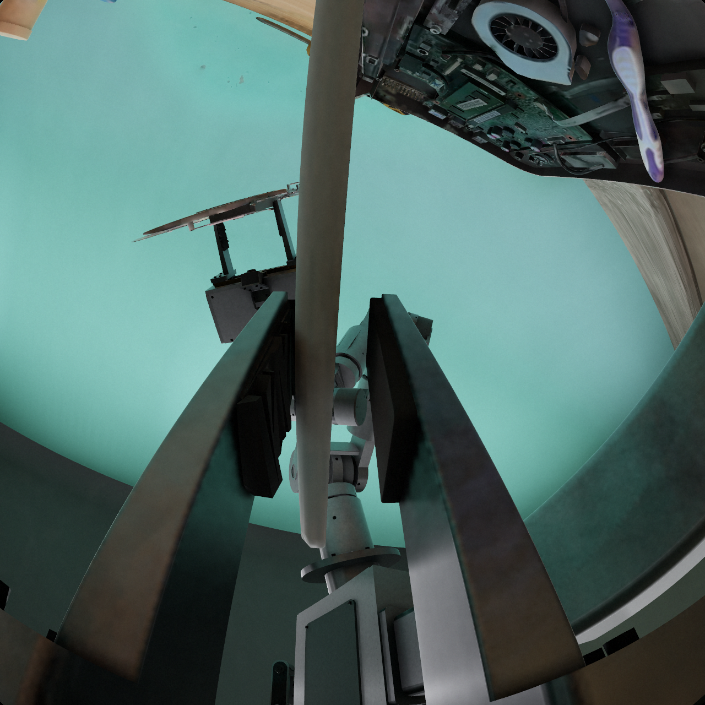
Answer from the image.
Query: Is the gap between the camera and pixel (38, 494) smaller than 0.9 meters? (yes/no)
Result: no
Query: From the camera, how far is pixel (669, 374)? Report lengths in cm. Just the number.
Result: 22.1
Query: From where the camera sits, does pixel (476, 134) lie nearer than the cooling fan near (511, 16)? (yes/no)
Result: no
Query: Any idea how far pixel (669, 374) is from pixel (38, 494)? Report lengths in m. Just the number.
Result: 2.174
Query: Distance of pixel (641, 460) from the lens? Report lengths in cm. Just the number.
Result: 21.6
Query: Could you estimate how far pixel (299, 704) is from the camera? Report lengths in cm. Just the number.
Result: 37.6
